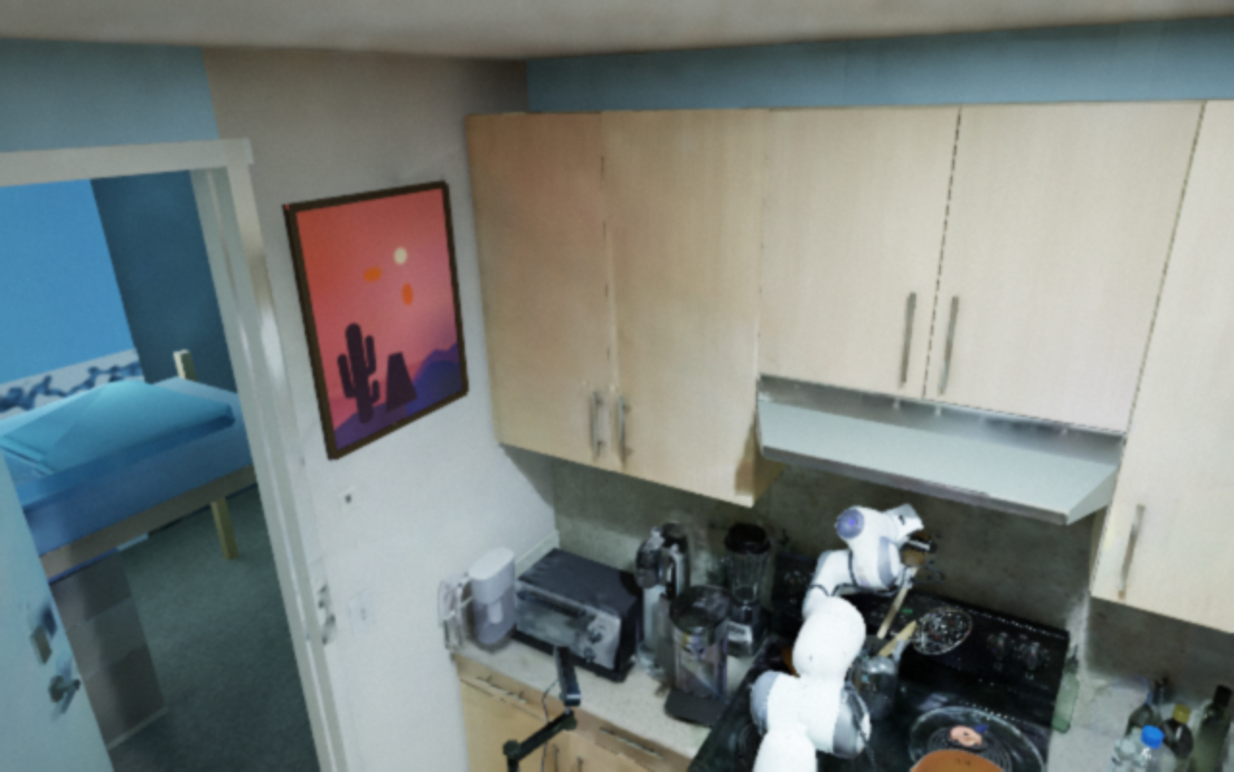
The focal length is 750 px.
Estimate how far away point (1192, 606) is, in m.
1.515
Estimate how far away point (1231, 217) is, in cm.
129.1
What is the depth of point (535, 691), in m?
2.279
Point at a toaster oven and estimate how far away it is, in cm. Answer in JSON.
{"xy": [560, 605], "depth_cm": 227.1}
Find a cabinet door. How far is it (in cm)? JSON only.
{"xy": [872, 176], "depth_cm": 157.6}
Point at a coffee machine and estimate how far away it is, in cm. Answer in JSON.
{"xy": [702, 699], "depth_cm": 212.3}
